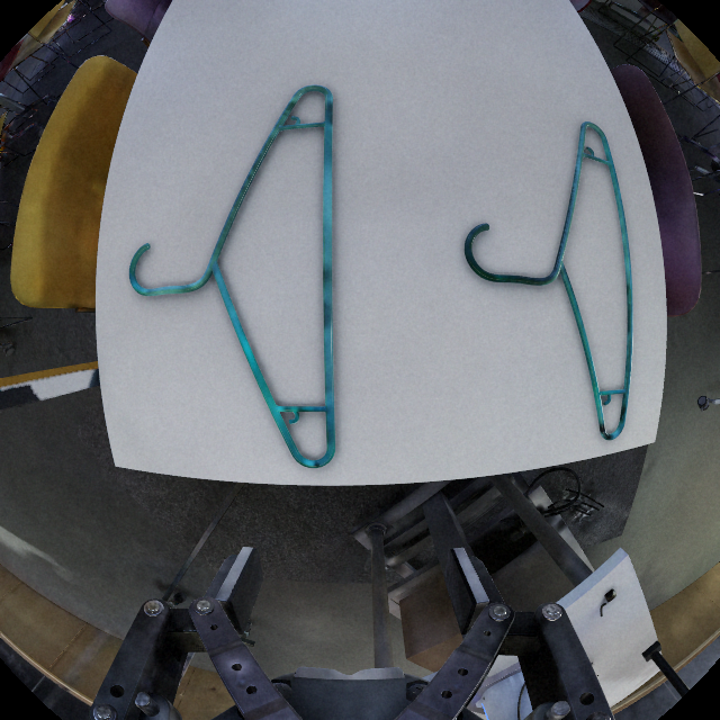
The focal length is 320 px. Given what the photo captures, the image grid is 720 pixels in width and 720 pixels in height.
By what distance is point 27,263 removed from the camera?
29.6cm

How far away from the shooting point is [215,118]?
27.4 centimetres

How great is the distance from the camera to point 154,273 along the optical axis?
0.29 metres

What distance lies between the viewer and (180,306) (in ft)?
0.98

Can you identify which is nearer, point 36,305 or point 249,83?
point 249,83

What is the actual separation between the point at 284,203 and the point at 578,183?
0.34 metres

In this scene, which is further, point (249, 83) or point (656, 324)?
point (656, 324)

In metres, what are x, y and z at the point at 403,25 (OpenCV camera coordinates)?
(0.057, -0.443, 0.258)

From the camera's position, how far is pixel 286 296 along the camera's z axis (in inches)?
11.71

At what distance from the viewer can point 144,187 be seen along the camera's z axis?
0.926 ft

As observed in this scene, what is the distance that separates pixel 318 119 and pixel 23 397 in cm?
41.9

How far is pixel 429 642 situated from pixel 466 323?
783mm

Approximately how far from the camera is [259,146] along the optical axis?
280 mm

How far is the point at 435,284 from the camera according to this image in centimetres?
29.6

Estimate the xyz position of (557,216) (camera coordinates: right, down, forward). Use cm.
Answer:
(22.0, -16.0, 28.7)

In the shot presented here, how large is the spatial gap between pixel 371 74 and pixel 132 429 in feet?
1.65
